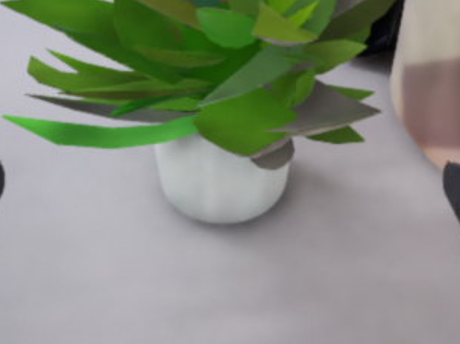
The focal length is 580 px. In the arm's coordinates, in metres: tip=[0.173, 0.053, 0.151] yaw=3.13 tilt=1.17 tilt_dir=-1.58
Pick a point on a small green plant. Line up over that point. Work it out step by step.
Small green plant: at (261, 46)
Spot straight below the gripper: (224, 318)
Offset right in the picture ≈ 0.012 m
Offset up in the picture ≈ 0.041 m
Picture right, in the arm's axes = (cos(yaw), sin(yaw)) = (cos(3.13), sin(3.13)) = (-1.000, 0.012)
Picture up, in the arm's axes = (-sin(yaw), cos(yaw)) = (-0.012, -1.000)
Move = offset right · picture right + offset up · picture up = 0.012 · (-1.000, 0.012) + 0.041 · (-0.012, -1.000) = (-0.012, -0.041) m
Target = tip + move = (0.173, 0.053) + (-0.012, -0.041) = (0.161, 0.012) m
Distance to move = √((-0.012)² + (-0.041)²) = 0.043 m
Lined up before the move (within 0.02 m)? 0.043 ≥ 0.02, so no
